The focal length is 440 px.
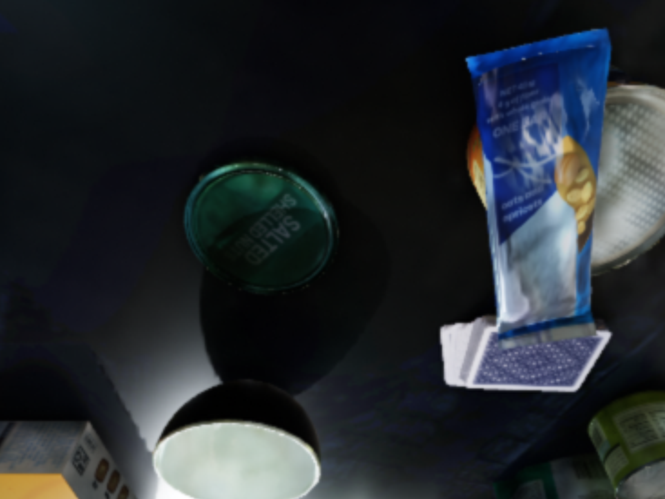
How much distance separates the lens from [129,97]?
235 mm

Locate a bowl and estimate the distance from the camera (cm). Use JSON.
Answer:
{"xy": [231, 459], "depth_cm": 34.8}

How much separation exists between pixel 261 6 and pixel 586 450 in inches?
17.40

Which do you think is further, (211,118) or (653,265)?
(653,265)

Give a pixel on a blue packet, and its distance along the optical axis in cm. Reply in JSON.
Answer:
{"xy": [546, 97], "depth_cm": 15.6}

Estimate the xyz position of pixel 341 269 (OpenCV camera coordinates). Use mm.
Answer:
(8, 15, 282)

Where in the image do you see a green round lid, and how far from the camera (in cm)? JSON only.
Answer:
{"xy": [272, 236], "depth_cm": 26.6}

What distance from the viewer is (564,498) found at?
355 mm

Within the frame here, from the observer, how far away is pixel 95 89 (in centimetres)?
23.4

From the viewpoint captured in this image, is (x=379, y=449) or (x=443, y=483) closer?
(x=379, y=449)

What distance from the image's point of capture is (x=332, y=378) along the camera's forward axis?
33.9 centimetres

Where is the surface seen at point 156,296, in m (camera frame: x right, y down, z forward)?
(-0.112, 0.034, 0.301)

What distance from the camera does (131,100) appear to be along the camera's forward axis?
236mm

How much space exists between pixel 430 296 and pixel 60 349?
0.266 m

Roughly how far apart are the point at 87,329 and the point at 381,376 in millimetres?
211

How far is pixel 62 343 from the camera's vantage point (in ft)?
1.078

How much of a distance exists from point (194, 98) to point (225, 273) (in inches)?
3.88

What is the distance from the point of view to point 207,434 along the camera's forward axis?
0.344 metres

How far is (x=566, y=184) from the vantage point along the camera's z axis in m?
0.164

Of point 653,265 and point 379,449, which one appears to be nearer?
point 653,265
